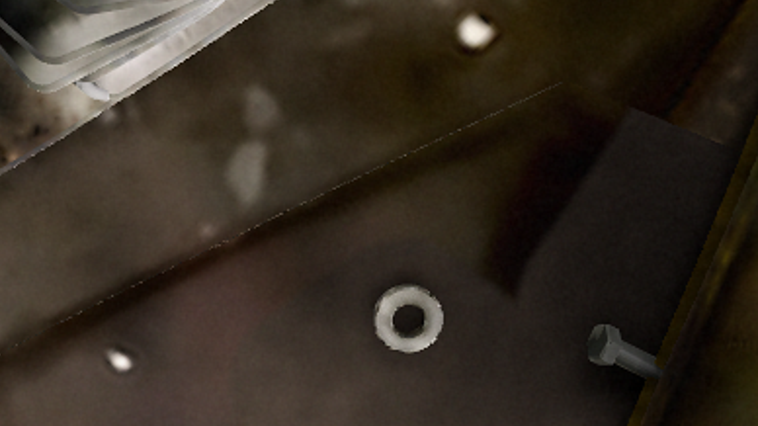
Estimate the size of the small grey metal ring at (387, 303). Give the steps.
Physical size ~ 1.5 cm
Opposite edges: (373, 318), (442, 318)
Apparent size = 442 - 373 = 69 px
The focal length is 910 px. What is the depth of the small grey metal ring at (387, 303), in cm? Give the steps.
Distance = focal length * physical size / apparent size = 910 * 1.5 / 69 = 19.8 cm
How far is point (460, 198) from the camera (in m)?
0.20
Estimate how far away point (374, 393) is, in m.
0.20
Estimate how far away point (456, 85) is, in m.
0.19
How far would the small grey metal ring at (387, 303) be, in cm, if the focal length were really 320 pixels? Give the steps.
Distance = focal length * physical size / apparent size = 320 * 1.5 / 69 = 7.0 cm
